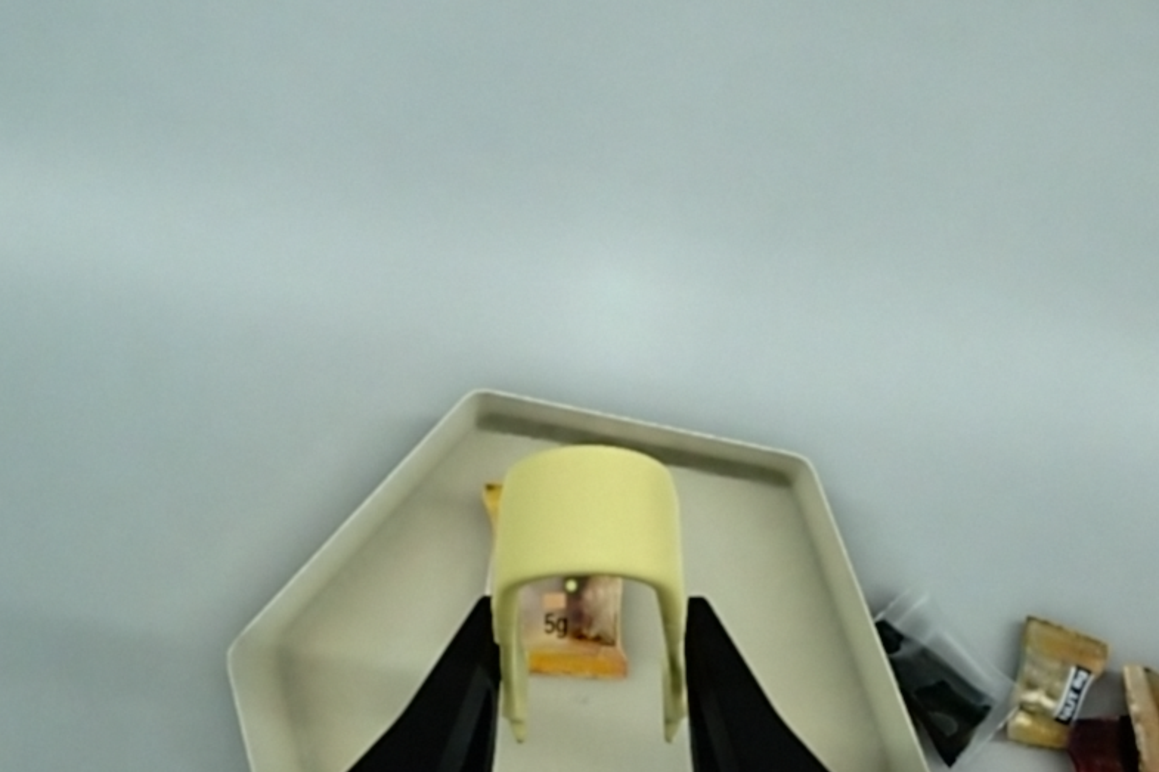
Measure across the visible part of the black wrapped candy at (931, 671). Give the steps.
True size ≈ 5.5 cm
Edges: (879, 614), (991, 736)
Size in pixels = sqrt((991 - 879)^2 + (736 - 614)^2) = 166 px
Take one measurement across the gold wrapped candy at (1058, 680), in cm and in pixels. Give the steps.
True size ≈ 4.0 cm
Edges: (1047, 746), (1068, 630)
Size in pixels = sqrt((1068 - 1047)^2 + (746 - 630)^2) = 118 px
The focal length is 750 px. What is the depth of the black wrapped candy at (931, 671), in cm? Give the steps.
Depth = focal length * true size / size in pixels = 750 * 5.5 / 166 = 24.8 cm
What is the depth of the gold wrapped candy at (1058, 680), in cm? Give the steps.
Depth = focal length * true size / size in pixels = 750 * 4.0 / 118 = 25.4 cm
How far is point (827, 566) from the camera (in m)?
0.264
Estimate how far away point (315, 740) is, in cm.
26.1
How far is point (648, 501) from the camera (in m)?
0.079
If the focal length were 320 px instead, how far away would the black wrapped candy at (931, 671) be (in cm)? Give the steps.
Depth = focal length * true size / size in pixels = 320 * 5.5 / 166 = 10.6 cm
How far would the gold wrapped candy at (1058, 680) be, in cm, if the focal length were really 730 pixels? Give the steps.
Depth = focal length * true size / size in pixels = 730 * 4.0 / 118 = 24.7 cm
